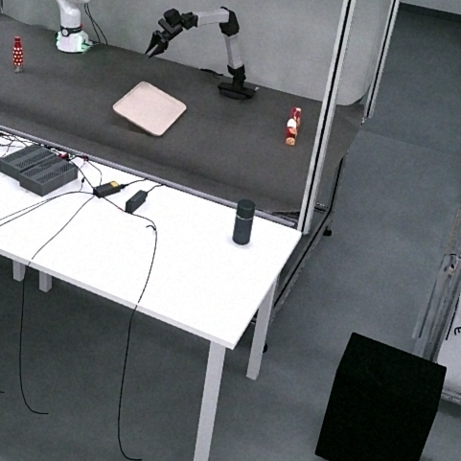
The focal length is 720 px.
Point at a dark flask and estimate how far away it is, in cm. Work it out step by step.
Location: (246, 214)
Edges: (240, 245), (247, 199)
Span in the image = sqrt((247 - 240)**2 + (245 - 199)**2) = 47 px
Actual span ~ 17.3 cm
Depth = focal length * actual span / span in the image = 720 * 17.3 / 47 = 265.0 cm
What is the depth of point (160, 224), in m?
2.707
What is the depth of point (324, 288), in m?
3.632
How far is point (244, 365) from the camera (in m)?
3.114
